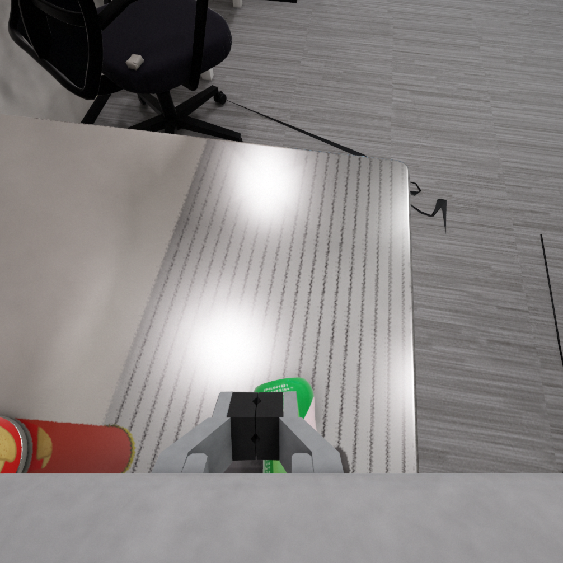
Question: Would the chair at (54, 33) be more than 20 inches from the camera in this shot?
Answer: yes

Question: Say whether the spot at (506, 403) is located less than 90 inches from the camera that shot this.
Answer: yes

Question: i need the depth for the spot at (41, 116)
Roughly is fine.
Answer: 51 inches

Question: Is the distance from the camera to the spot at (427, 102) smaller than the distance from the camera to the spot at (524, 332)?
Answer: no

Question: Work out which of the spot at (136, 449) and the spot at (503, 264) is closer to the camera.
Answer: the spot at (136, 449)

